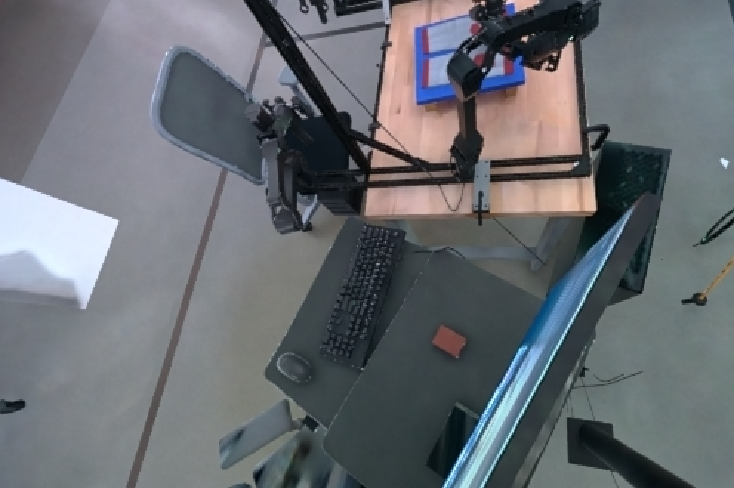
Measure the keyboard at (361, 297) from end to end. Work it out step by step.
True size ≈ 44.0 cm
Edges: (340, 362), (385, 226)
Size in pixels = sqrt((385 - 340)^2 + (362 - 226)^2) = 143 px
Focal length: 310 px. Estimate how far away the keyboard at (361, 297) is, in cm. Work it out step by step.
Depth = focal length * true size / size in pixels = 310 * 44.0 / 143 = 95.4 cm
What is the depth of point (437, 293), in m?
0.837
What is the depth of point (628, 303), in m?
1.573
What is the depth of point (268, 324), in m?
2.029
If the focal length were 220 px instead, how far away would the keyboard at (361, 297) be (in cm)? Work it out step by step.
Depth = focal length * true size / size in pixels = 220 * 44.0 / 143 = 67.7 cm
